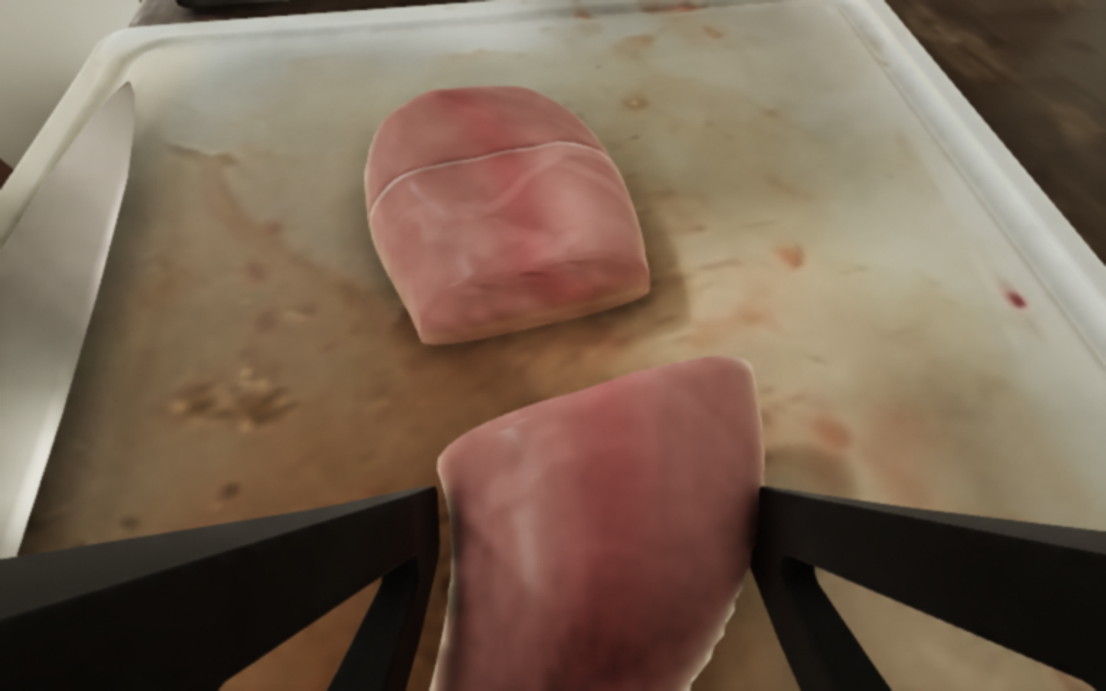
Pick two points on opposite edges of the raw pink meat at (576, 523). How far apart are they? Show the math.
True span ≈ 5.4 cm
Endpoints: (451, 523), (757, 523)
Apparent span = 757 − 451 = 306 px
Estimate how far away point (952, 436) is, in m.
0.13
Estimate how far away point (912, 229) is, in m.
0.17
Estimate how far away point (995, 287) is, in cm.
15.7
